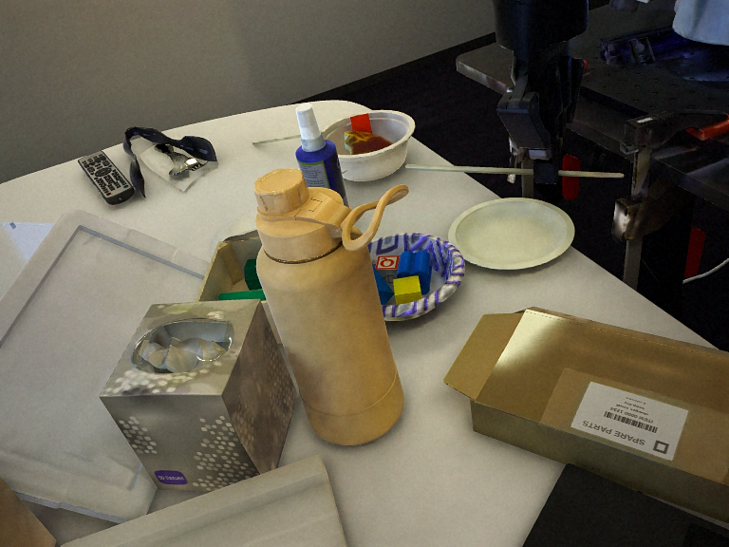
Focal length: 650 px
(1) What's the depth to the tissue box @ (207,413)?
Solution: About 20.3 in.
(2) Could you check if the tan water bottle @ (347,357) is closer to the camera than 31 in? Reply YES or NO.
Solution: YES
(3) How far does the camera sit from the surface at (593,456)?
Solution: It's about 20.3 in away.
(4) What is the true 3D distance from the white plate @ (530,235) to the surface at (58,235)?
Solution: ~21.7 in
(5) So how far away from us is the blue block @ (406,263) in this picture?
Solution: Roughly 29.1 in.
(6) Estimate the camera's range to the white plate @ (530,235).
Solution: It's 31.4 in away.
